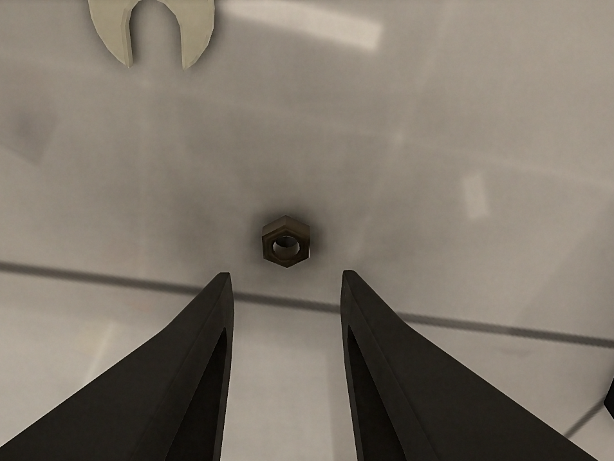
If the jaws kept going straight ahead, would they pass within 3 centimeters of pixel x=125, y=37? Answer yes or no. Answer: No.
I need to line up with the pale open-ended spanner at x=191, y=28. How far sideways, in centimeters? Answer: The left/right gap between the gripper fingers and the pale open-ended spanner at x=191, y=28 measures 1.8 centimeters to the left.
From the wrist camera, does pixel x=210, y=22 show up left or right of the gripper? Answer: From the hand's current position, pixel x=210, y=22 is to the left.
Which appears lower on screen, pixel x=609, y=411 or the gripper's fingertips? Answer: Pixel x=609, y=411 is lower in the photo.
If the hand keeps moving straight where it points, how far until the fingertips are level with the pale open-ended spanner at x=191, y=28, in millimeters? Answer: The approach depth from the fingertips to the pale open-ended spanner at x=191, y=28 is about 6 millimeters.
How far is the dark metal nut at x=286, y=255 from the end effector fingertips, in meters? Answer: Straight-line range from the fingertips to the dark metal nut at x=286, y=255: 0.009 meters.
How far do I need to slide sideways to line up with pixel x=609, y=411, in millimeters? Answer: Centering the tool tip on pixel x=609, y=411 calls for a sideways translation of 126 millimeters to the right.
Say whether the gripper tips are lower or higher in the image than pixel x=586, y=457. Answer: The gripper tips are higher in the image.
